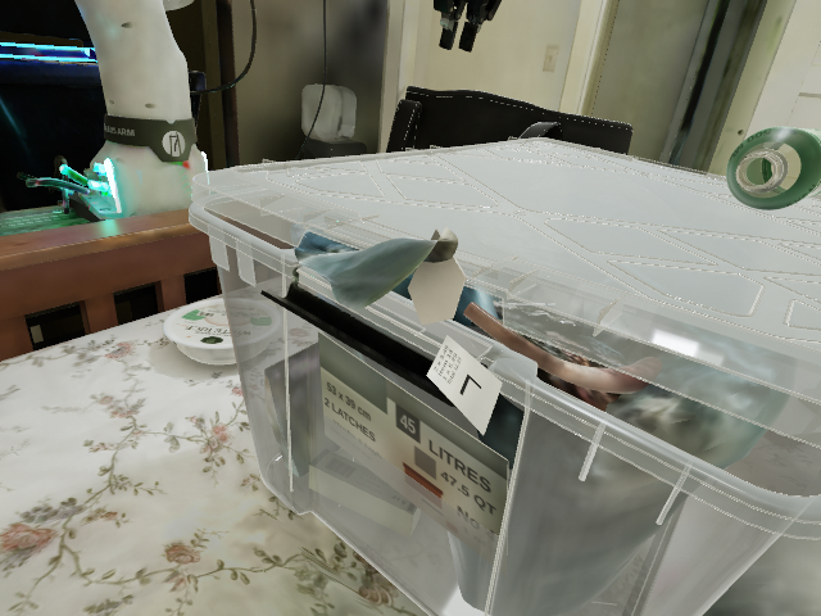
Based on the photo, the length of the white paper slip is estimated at 3.2 cm.
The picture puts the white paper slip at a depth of 20.0 cm.
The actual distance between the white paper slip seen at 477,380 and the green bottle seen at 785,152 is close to 34.5 cm.
